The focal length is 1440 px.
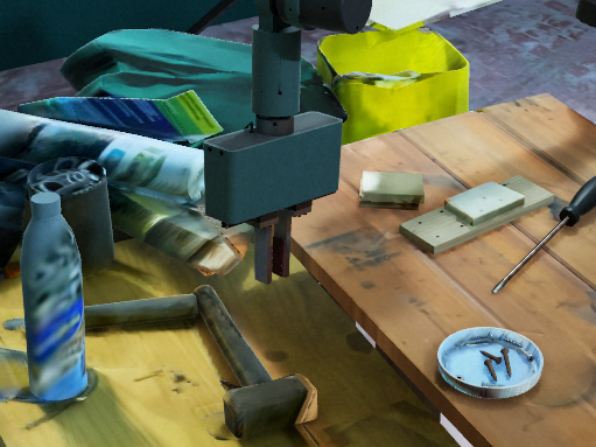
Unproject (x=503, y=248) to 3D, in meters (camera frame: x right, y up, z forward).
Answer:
(0.220, -0.026, 1.554)

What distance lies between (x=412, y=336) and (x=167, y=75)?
2.351ft

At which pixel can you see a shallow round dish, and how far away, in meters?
(467, 351), 1.391 meters

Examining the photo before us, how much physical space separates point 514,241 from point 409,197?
12.8cm

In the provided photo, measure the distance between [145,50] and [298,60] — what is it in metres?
0.754

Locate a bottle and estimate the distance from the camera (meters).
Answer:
(58, 330), 1.517 meters

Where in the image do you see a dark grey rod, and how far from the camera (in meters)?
(132,313), 1.669 meters

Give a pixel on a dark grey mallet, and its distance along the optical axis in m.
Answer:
(279, 409), 1.502 m

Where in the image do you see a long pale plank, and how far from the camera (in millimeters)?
[450,229], 1566 millimeters

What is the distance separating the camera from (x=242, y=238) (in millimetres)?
1711

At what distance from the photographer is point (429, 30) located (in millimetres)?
2053

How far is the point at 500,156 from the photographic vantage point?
1.727 m

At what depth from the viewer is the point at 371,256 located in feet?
5.069

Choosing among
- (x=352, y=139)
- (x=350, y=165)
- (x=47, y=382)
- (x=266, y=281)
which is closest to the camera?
(x=266, y=281)

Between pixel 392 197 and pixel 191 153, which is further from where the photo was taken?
pixel 191 153

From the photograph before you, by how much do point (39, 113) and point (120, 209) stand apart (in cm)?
23.3

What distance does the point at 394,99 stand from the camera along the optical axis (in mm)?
1943

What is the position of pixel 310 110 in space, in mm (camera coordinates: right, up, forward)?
(17, 150, 1916)

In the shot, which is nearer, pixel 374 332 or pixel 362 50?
pixel 374 332

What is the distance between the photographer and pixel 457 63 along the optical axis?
199.3 cm

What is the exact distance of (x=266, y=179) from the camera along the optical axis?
1.372m

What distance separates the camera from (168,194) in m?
1.794
